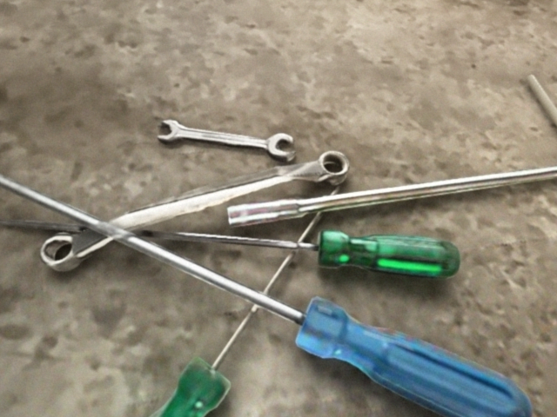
How far away from the viewer does the silver ring spanner @ column 232, row 186 sit? Answer in a sentence.
The depth is 9.0 in.
Estimate the distance between the camera and the green handled screwdriver @ column 430, row 251. Answer in a sentence.
It's roughly 8.3 in from the lens.
Looking at this photo, what's the depth of the small open-ended spanner @ column 189, row 134? Answer in a sentence.
I'd estimate 10.6 in.
In the actual world, the small open-ended spanner @ column 189, row 134 is how far from the blue handled screwdriver @ column 419, row 380? Tell me briefly.
approx 9.0 in
Need depth of pixel column 537, row 169 from the camera. Answer in a sentence.
The camera is 10.4 in from pixel column 537, row 169.
Estimate depth: pixel column 322, row 234. Tell me briefly.
8.6 in, roughly.
Between pixel column 245, row 241 and the blue handled screwdriver @ column 419, row 380, which is further from where the shot was taken? Tell me briefly.
Probably pixel column 245, row 241.
Estimate how far from the lens pixel column 92, row 250 is. Tell me briefly.
Somewhere near 8.7 in.
